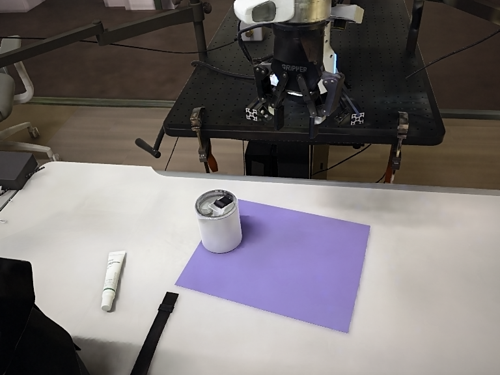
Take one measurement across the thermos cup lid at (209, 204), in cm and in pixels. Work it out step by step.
Physical span ≈ 8.4 cm
Endpoints: (194, 207), (237, 200)
Span in the image = √((237 - 194)² + (207 - 200)²) = 44 px
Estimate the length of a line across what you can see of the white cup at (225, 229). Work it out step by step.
Physical span ≈ 8.2 cm
Endpoints: (200, 235), (240, 226)
Span in the image = √((240 - 200)² + (235 - 226)²) = 41 px
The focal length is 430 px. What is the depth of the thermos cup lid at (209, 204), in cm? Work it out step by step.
Depth = focal length × physical span / span in the image = 430 × 8.4 / 44 = 82.1 cm
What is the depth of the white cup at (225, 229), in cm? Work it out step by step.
Depth = focal length × physical span / span in the image = 430 × 8.2 / 41 = 86.0 cm
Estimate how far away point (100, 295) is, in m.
0.816
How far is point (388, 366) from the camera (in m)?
0.671
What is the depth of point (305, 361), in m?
0.688
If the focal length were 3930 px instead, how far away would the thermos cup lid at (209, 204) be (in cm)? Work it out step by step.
Depth = focal length × physical span / span in the image = 3930 × 8.4 / 44 = 750.3 cm
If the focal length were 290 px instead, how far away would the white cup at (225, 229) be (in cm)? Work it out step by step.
Depth = focal length × physical span / span in the image = 290 × 8.2 / 41 = 58.0 cm
